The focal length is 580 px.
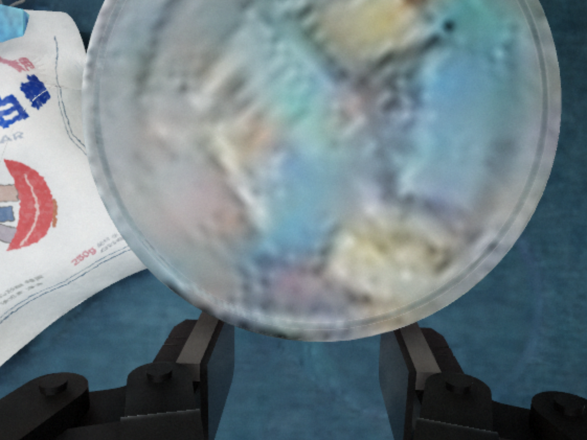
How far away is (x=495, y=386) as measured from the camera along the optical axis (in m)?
0.30

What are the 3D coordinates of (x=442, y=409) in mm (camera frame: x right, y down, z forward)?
(26, 33, 101)

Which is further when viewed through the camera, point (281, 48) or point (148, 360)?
point (148, 360)

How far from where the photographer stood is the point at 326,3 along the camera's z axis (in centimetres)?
12.9

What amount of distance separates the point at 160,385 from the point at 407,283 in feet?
0.18

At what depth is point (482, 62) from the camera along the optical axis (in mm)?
128

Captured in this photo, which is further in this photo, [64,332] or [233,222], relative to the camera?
[64,332]

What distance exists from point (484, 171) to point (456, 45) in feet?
0.09

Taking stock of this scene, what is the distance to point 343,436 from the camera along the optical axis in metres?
0.30

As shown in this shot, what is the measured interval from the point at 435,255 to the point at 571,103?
21.5 cm

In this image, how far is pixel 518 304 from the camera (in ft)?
0.98

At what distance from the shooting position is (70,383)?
4.18 inches

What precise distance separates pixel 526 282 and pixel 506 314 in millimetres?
19

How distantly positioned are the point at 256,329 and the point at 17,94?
174 millimetres

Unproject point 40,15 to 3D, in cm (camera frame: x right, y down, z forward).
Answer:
(-12.2, -9.9, 27.8)

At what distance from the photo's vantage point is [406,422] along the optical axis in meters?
0.12

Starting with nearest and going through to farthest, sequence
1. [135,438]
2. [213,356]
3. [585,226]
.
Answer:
1. [135,438]
2. [213,356]
3. [585,226]

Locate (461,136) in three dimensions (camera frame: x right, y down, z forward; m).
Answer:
(0.037, -0.018, 0.127)

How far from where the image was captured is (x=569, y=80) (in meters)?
0.30

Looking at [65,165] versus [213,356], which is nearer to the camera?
[213,356]

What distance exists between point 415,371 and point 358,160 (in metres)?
0.05

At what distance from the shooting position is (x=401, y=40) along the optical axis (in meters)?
0.13

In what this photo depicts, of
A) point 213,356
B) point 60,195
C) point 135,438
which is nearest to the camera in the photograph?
point 135,438
